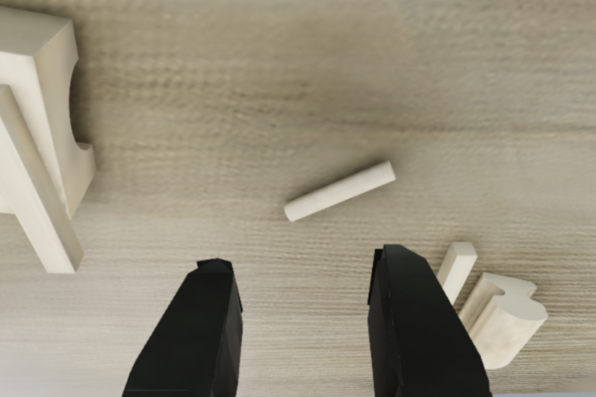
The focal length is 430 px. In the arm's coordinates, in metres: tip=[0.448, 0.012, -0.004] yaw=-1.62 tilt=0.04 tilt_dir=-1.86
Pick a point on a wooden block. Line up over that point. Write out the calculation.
Wooden block: pixel (493, 312)
Where the gripper would land: (297, 132)
Gap right in the image ≈ 0.098 m
Gap up in the image ≈ -0.092 m
Image right, in the arm's axes = (cos(yaw), sin(yaw)) = (cos(-1.62), sin(-1.62)) = (-0.049, -0.999)
Image up, in the arm's axes = (-sin(yaw), cos(yaw)) = (0.999, -0.049)
Move = gap right * image right + gap up * image up = 0.098 * (-0.049, -0.999) + (-0.092) * (0.999, -0.049) = (-0.097, -0.093) m
Goal = tip + move = (0.448, 0.012) + (-0.097, -0.093) = (0.351, -0.081) m
Distance to move = sqrt((-0.097)^2 + (-0.093)^2) = 0.134 m
Lined up to begin with (within 0.02 m)? 0.134 >= 0.02, so no
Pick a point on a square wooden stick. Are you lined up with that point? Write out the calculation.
Square wooden stick: pixel (10, 139)
Where the gripper would land: (297, 132)
Gap right in the image ≈ -0.080 m
Gap up in the image ≈ 0.024 m
Image right, in the arm's axes = (cos(yaw), sin(yaw)) = (cos(-1.62), sin(-1.62)) = (-0.049, -0.999)
Image up, in the arm's axes = (-sin(yaw), cos(yaw)) = (0.999, -0.049)
Move = gap right * image right + gap up * image up = -0.080 * (-0.049, -0.999) + 0.024 * (0.999, -0.049) = (0.028, 0.079) m
Goal = tip + move = (0.448, 0.012) + (0.028, 0.079) = (0.476, 0.091) m
Distance to move = sqrt(0.028^2 + 0.079^2) = 0.084 m
Lined up (within 0.02 m)? 0.084 >= 0.02, so no
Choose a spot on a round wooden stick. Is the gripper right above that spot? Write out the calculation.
Round wooden stick: pixel (375, 172)
Where the gripper would land: (297, 132)
Gap right in the image ≈ 0.031 m
Gap up in the image ≈ -0.016 m
Image right, in the arm's axes = (cos(yaw), sin(yaw)) = (cos(-1.62), sin(-1.62)) = (-0.049, -0.999)
Image up, in the arm's axes = (-sin(yaw), cos(yaw)) = (0.999, -0.049)
Move = gap right * image right + gap up * image up = 0.031 * (-0.049, -0.999) + (-0.016) * (0.999, -0.049) = (-0.018, -0.030) m
Goal = tip + move = (0.448, 0.012) + (-0.018, -0.030) = (0.430, -0.018) m
Distance to move = sqrt((-0.018)^2 + (-0.030)^2) = 0.035 m
Lined up (within 0.02 m)? 0.035 >= 0.02, so no
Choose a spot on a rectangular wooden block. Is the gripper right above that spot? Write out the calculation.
Rectangular wooden block: pixel (1, 34)
Where the gripper would land: (297, 132)
Gap right in the image ≈ -0.082 m
Gap up in the image ≈ 0.046 m
Image right, in the arm's axes = (cos(yaw), sin(yaw)) = (cos(-1.62), sin(-1.62)) = (-0.049, -0.999)
Image up, in the arm's axes = (-sin(yaw), cos(yaw)) = (0.999, -0.049)
Move = gap right * image right + gap up * image up = -0.082 * (-0.049, -0.999) + 0.046 * (0.999, -0.049) = (0.050, 0.080) m
Goal = tip + move = (0.448, 0.012) + (0.050, 0.080) = (0.498, 0.092) m
Distance to move = sqrt(0.050^2 + 0.080^2) = 0.094 m
Lined up (within 0.02 m)? 0.094 >= 0.02, so no
